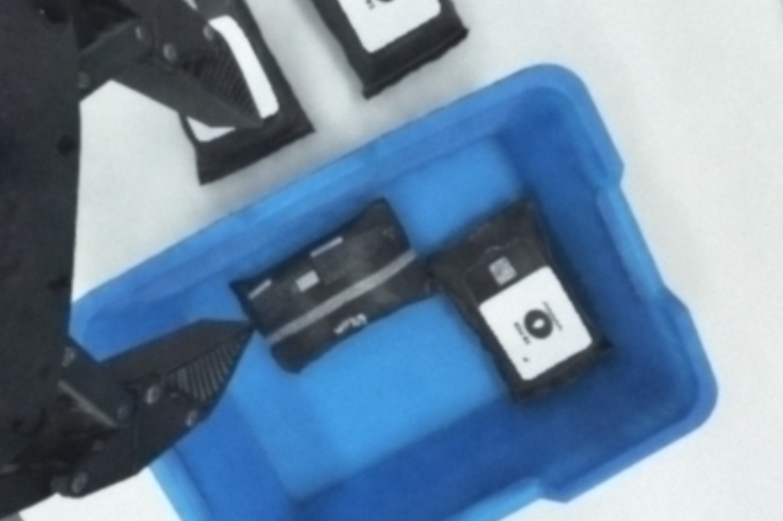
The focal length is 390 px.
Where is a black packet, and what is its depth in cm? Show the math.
Pixel: (322, 274)
Endpoints: (309, 243), (359, 332)
Apparent span = √((359 - 309)² + (332 - 243)²) = 102 px
Physical span ≈ 7.1 cm
Depth = focal length · physical span / apparent span = 390 · 7.1 / 102 = 27.1 cm
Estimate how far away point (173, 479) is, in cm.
22.5
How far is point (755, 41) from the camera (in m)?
0.296
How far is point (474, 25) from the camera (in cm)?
28.3
